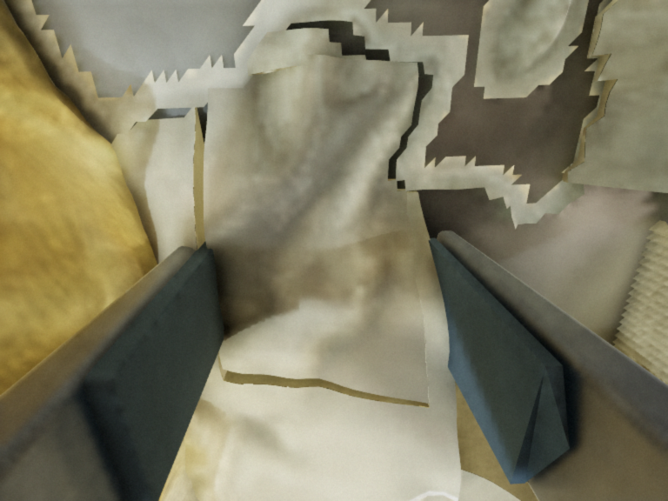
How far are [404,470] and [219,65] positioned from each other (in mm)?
96

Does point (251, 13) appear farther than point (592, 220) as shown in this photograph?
No

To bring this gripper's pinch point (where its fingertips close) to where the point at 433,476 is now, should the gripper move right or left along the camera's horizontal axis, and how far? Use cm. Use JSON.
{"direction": "right", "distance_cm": 2.3}

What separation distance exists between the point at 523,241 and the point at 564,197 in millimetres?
14

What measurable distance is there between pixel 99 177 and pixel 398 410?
7.7 centimetres

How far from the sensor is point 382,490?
7.6 centimetres

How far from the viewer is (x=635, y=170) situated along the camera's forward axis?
0.236ft

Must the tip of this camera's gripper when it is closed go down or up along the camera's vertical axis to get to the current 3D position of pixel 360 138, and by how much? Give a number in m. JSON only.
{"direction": "up", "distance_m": 0.029}

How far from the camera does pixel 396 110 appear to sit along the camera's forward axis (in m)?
0.067

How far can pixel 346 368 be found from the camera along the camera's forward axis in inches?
2.81

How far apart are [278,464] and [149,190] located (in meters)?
0.074

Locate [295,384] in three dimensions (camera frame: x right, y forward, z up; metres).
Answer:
(-0.009, 0.075, -0.031)

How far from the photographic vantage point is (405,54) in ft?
0.229

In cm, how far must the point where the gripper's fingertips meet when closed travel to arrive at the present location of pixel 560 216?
6.5

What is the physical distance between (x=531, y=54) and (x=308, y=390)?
8.6cm

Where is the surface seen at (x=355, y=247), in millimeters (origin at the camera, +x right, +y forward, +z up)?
(4, 69, 1)

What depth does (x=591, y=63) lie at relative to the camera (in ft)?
0.244

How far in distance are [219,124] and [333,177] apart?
0.087 feet

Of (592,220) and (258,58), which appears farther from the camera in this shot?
(592,220)

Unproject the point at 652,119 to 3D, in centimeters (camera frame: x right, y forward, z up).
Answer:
(6.7, 6.9, 2.7)

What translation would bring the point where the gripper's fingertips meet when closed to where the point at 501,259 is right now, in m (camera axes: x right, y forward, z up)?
(0.049, 0.013, 0.004)

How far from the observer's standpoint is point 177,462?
0.271 ft

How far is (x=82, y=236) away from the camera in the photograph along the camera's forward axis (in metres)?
0.060

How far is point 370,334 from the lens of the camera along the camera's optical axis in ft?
0.230
